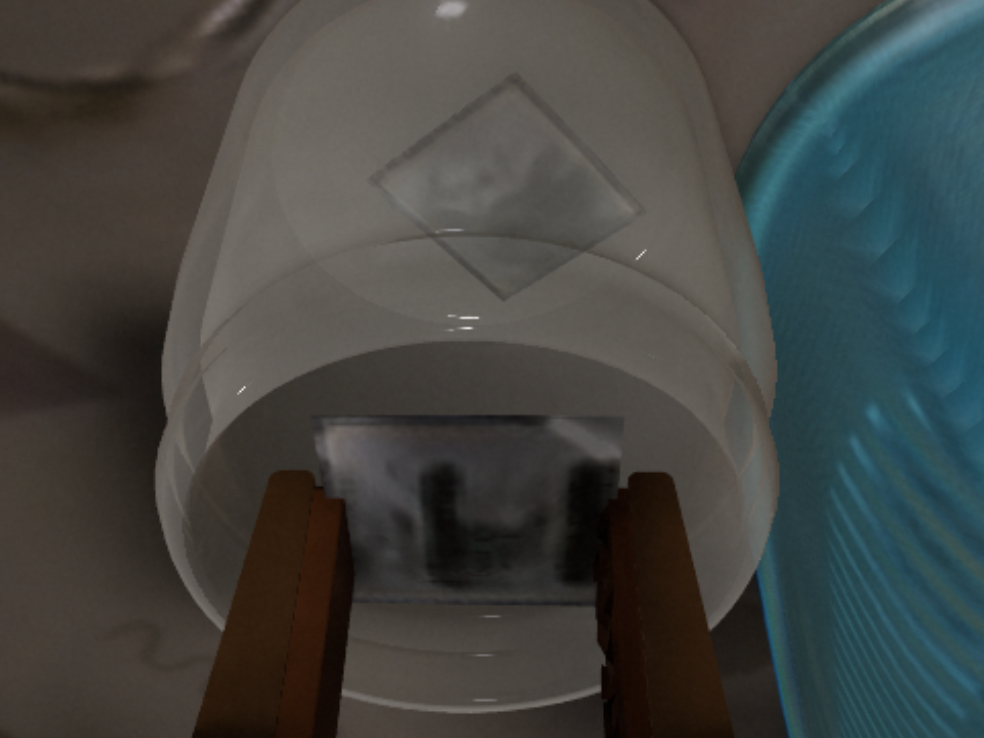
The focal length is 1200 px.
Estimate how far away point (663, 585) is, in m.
0.105
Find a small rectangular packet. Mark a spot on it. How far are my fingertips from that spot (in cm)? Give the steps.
Where the fingertips would meet: pixel (472, 522), depth ≈ 11.9 cm
Small rectangular packet: pixel (534, 514), depth ≈ 11.2 cm
Forward = object depth - fingertip depth = 11.2 - 11.9 = -0.7 cm
Right of the fingertips ≈ 0.6 cm
Down from the fingertips ≈ -0.2 cm
Total distance = √(forward² + right² + down²) = √((-0.7)² + 0.6² + (-0.2)²) = 0.9 cm
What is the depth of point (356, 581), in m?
0.122
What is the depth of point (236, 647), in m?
0.101
